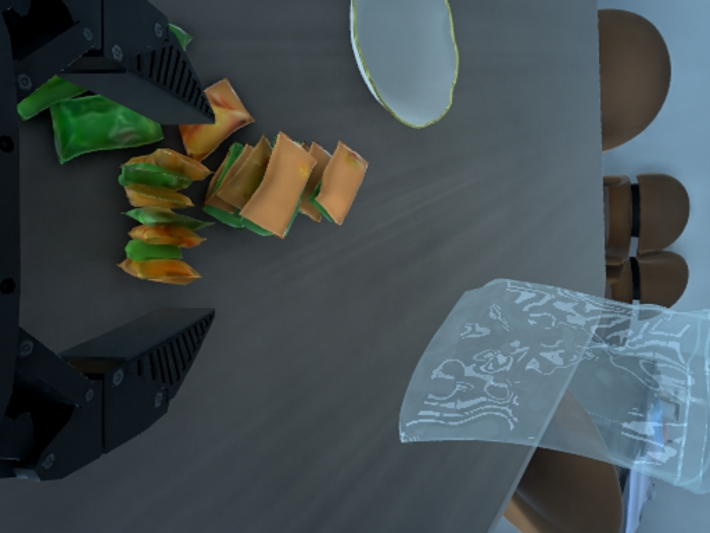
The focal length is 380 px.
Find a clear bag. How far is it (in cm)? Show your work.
Pixel: (584, 361)
Opposite edges: (565, 452), (583, 293)
Span in pixels = √((583 − 565)² + (452 − 293)²) = 160 px
True span ≈ 14.1 cm
Distance from the camera = focal length × true span ÷ span in pixels = 380 × 14.1 ÷ 160 = 33.5 cm
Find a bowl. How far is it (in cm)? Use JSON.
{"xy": [413, 3], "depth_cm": 37.4}
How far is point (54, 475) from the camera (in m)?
0.093
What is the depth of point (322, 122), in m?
0.306
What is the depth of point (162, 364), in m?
0.140
